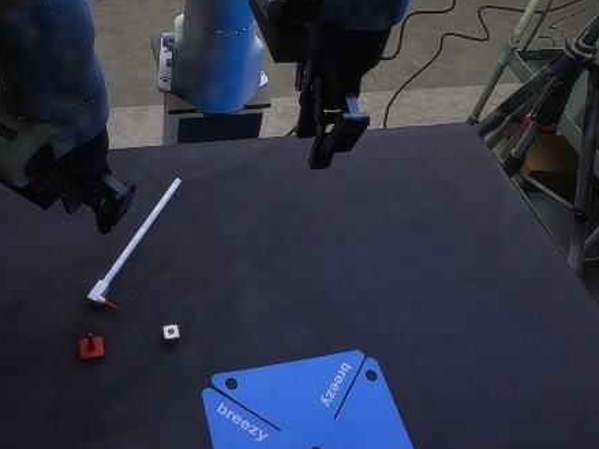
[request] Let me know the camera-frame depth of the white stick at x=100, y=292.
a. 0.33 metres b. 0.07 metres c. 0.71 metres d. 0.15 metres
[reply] c.
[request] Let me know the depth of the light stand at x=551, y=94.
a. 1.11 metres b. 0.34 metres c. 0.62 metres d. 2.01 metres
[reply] a.
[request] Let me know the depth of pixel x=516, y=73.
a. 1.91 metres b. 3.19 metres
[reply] a.
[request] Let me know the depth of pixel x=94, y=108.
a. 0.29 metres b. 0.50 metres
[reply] b.
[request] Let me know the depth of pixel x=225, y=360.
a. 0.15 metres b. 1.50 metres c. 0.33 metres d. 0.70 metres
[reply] d.
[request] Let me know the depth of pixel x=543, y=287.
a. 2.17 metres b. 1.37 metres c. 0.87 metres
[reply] c.
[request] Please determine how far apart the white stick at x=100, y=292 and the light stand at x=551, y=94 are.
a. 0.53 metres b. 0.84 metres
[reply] b.
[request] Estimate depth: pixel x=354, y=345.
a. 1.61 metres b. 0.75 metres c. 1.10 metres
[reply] b.
